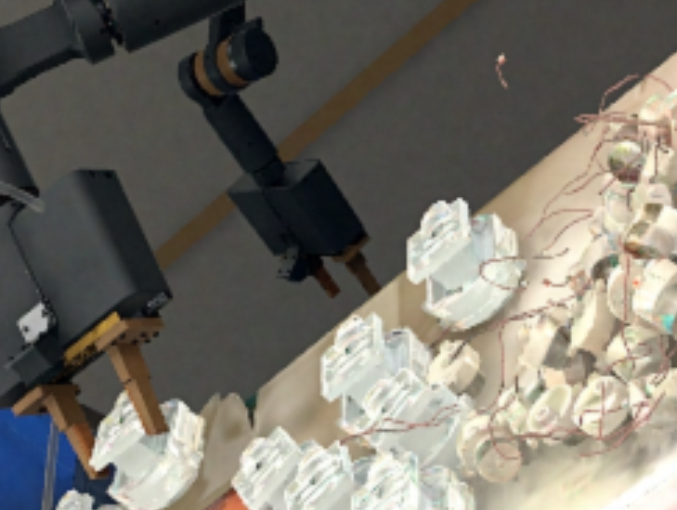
The camera depth at the white housing seen at x=174, y=452 is 1.5 metres.
From the camera, the surface at x=227, y=40 is more distant than the surface at x=477, y=307 by 1.0 metres.
The depth of the surface at x=9, y=486 is 2.1 metres.
The white housing seen at x=174, y=452 and the surface at x=227, y=40 are 1.1 metres apart.
The camera is separated from the surface at x=165, y=497 by 1.5 metres.
The camera is separated from the surface at x=500, y=232 by 1.5 metres.
